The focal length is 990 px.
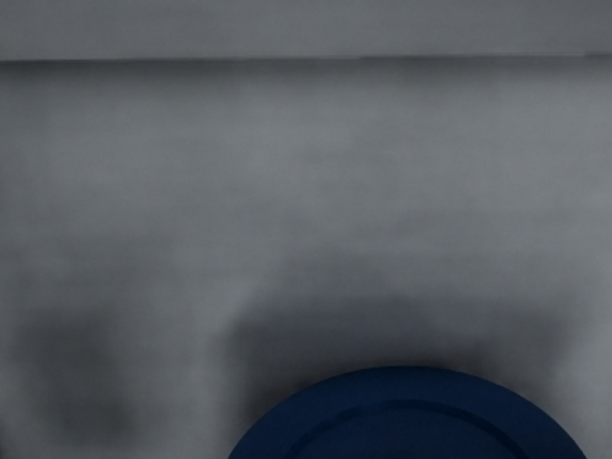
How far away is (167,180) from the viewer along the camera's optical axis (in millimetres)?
84

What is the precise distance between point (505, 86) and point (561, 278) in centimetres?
2.1

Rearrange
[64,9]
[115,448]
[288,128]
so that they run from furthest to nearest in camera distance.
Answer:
1. [115,448]
2. [288,128]
3. [64,9]

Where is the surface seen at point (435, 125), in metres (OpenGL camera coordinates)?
(0.011, 0.009, -0.081)

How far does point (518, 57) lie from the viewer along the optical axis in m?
0.077

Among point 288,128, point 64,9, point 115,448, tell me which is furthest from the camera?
point 115,448

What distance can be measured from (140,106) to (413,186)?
0.078 ft

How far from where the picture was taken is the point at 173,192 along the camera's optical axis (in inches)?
3.33

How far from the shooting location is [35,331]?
9.3 cm

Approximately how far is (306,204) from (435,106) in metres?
0.014

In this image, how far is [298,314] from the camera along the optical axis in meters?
0.093

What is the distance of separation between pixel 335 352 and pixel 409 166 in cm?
2.2

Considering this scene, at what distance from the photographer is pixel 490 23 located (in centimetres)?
6.1

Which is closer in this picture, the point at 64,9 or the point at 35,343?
the point at 64,9

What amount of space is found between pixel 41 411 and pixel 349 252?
36mm

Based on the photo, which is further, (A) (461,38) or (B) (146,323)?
(B) (146,323)

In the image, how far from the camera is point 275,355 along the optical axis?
0.313 ft

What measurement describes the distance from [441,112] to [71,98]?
0.097 feet

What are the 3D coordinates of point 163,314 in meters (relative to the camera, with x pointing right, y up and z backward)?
(-0.013, -0.008, -0.092)

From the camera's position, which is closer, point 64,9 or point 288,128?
point 64,9

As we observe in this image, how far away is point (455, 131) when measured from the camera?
81mm

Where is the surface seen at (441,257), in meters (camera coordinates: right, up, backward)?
(0.012, -0.003, -0.089)

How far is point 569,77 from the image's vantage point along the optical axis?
0.078 meters
